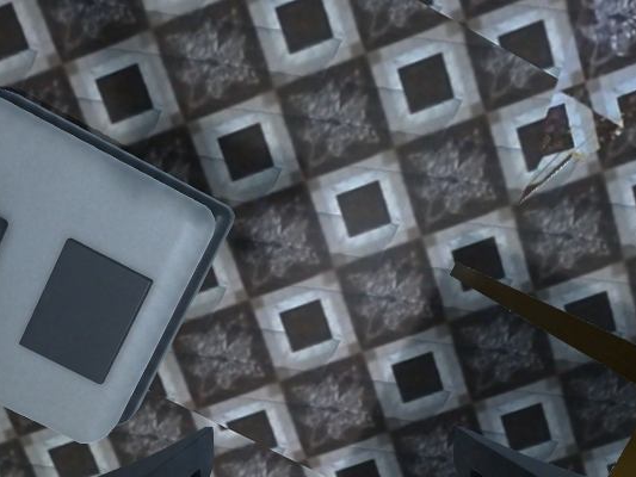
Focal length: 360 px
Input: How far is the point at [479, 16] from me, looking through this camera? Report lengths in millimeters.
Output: about 710 mm
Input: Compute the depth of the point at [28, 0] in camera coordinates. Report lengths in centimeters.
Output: about 71.9 cm
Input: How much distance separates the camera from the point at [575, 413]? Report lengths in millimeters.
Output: about 794 mm
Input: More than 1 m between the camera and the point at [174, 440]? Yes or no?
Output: no
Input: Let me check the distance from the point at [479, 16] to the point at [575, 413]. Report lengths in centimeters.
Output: about 87.4 cm
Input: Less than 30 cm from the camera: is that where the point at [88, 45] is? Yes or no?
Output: no
